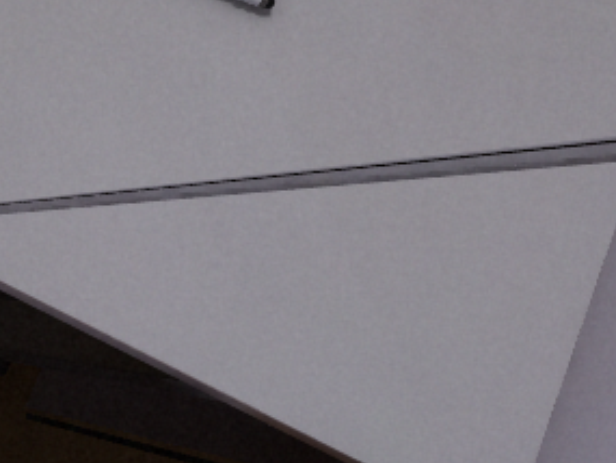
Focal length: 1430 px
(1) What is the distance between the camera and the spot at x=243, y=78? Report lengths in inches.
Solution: By my estimate, the spot at x=243, y=78 is 27.8 in from the camera.
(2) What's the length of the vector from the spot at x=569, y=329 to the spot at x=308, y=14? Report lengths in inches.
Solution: Going straight from the spot at x=569, y=329 to the spot at x=308, y=14 covers 9.5 in.
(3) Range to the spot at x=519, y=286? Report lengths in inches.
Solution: The spot at x=519, y=286 lies at roughly 31.5 in from the camera.
